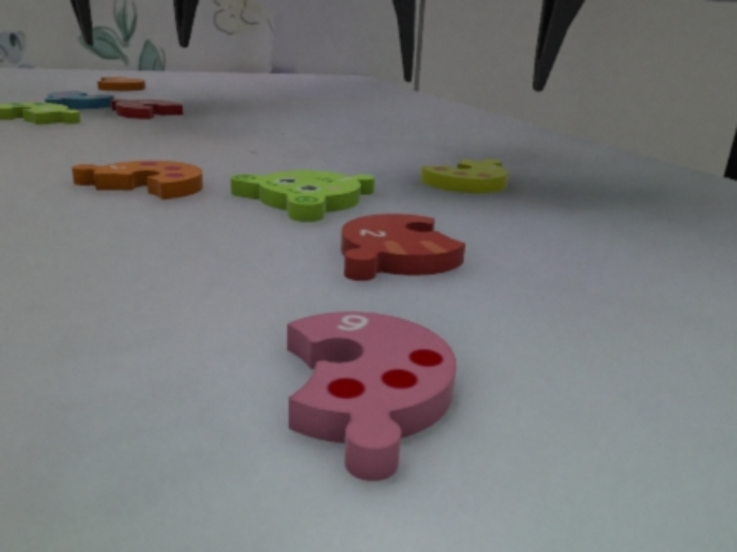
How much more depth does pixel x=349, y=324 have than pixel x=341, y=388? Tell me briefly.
2.9 centimeters farther.
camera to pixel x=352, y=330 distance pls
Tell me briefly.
The depth is 16.9 centimeters.
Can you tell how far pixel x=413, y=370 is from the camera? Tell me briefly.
I'd estimate 15.1 centimeters.
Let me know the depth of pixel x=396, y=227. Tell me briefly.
25.2 centimeters from the camera.
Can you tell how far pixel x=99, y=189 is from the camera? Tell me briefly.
Pixel x=99, y=189 sits about 30.6 centimeters away.
